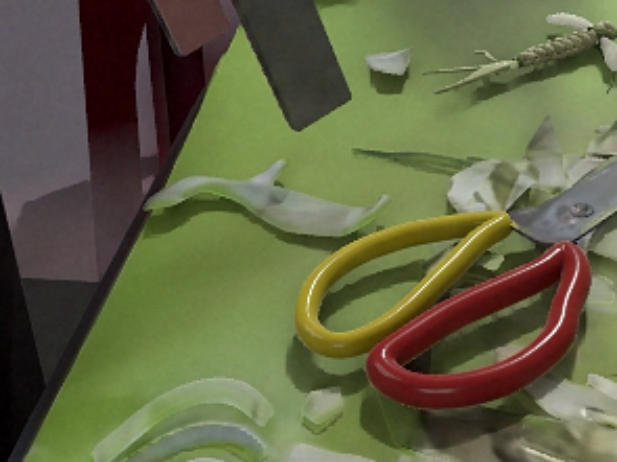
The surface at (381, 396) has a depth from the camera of 653 mm.
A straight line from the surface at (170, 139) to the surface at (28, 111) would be 248 mm long.
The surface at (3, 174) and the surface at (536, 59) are 1652 mm apart.
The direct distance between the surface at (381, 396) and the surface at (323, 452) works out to 35 mm.
